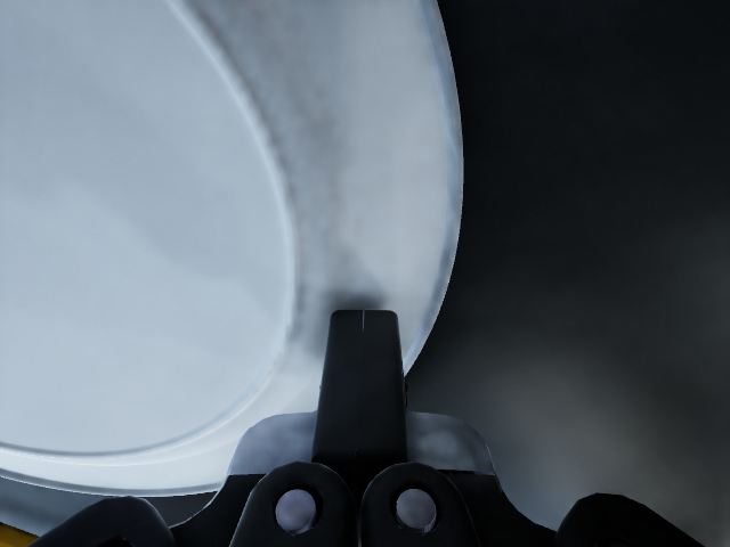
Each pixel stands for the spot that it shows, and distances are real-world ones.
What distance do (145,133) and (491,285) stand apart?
0.077 metres

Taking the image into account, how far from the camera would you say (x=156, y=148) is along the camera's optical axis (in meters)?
0.062

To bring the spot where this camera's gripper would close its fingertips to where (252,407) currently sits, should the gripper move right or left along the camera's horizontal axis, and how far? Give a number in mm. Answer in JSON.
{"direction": "left", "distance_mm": 28}

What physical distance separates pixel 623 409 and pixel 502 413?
35 millimetres

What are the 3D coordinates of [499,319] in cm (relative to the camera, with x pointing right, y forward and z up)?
(3.4, 9.2, -1.2)

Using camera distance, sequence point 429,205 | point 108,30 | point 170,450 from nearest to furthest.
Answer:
1. point 108,30
2. point 429,205
3. point 170,450

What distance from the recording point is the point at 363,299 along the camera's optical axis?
82 mm

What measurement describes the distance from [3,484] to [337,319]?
0.145 metres

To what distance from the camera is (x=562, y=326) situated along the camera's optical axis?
0.093 meters

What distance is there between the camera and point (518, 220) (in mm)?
80

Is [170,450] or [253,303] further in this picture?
[170,450]

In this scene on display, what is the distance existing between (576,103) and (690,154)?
0.027 metres

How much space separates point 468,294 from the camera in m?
0.089

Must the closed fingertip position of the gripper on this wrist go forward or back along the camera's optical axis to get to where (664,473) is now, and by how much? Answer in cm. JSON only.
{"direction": "forward", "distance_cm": 3.4}

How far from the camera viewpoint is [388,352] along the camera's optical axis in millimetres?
66

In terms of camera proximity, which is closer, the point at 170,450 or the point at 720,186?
the point at 720,186

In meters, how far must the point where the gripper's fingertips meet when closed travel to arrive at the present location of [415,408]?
0.035

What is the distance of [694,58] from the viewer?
0.065m

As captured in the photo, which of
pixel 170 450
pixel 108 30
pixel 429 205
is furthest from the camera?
pixel 170 450

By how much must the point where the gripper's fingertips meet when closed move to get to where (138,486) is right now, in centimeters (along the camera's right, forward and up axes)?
(-7.5, 3.5, -5.4)

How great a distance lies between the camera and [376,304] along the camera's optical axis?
0.274ft

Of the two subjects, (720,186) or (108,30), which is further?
(720,186)

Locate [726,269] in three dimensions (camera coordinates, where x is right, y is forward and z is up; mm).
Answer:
(84, 85, 1)

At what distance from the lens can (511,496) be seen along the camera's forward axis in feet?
0.413

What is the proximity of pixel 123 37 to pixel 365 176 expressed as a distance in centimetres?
4.3

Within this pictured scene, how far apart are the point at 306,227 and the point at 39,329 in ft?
0.213

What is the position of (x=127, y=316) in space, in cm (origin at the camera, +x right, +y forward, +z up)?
(-5.1, 7.8, -0.9)
